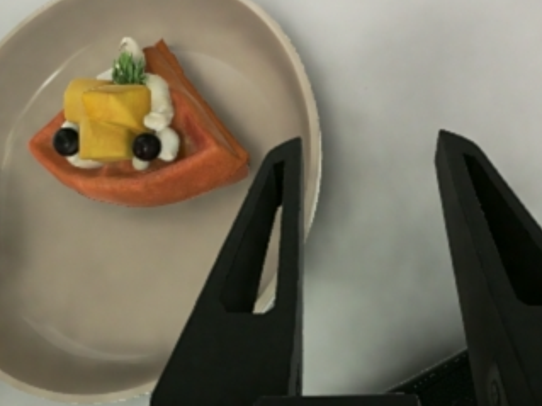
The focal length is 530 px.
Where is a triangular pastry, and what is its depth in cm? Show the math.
Location: (129, 129)
Edges: (76, 190), (200, 96)
Apparent size = sqrt((200 - 76)**2 + (190 - 96)**2) = 156 px
Real size ~ 7.1 cm
Depth = focal length * real size / apparent size = 530 * 7.1 / 156 = 24.1 cm
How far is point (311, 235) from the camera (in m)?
0.25
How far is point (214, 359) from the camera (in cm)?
6.9
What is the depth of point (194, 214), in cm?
26.4
